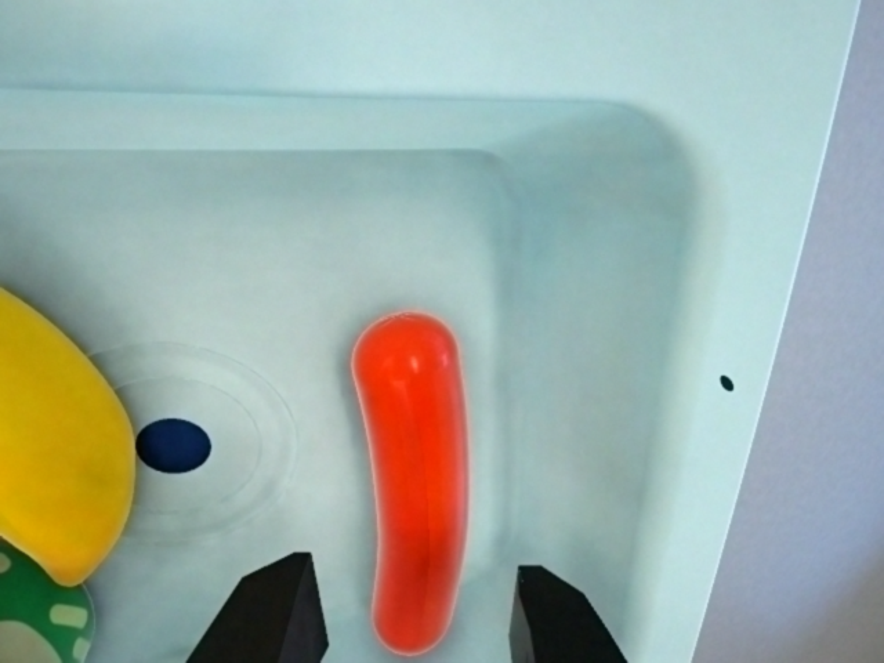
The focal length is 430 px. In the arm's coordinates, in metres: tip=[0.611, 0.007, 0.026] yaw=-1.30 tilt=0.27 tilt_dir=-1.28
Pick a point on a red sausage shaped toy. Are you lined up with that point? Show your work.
Red sausage shaped toy: at (430, 466)
Going straight down, the gripper lands at: (396, 513)
Error right in the image ≈ 0.008 m
Error up in the image ≈ 0.015 m
Image right, in the arm's axes = (cos(yaw), sin(yaw)) = (cos(-1.30), sin(-1.30)) = (0.267, -0.964)
Image up, in the arm's axes = (-sin(yaw), cos(yaw)) = (0.964, 0.267)
Move = error right * image right + error up * image up = 0.008 * (0.267, -0.964) + 0.015 * (0.964, 0.267) = (0.017, -0.004) m
Target = tip + move = (0.611, 0.007) + (0.017, -0.004) = (0.628, 0.003) m
Distance to move = sqrt(0.017^2 + (-0.004)^2) = 0.017 m
Lined up (within 0.02 m)? 0.017 < 0.02, so yes
